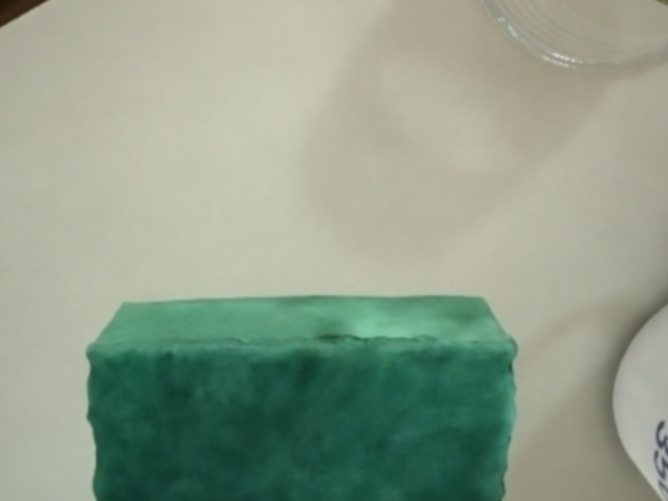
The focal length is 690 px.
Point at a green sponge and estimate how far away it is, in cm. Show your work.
Pixel: (236, 462)
Edge pixels: (94, 472), (506, 472)
Size in pixels = 506 - 94 = 412 px
Physical size: about 5.9 cm
Depth = focal length * physical size / size in pixels = 690 * 5.9 / 412 = 9.9 cm
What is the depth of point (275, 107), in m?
0.231
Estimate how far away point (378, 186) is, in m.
0.238
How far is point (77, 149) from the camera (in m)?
0.234
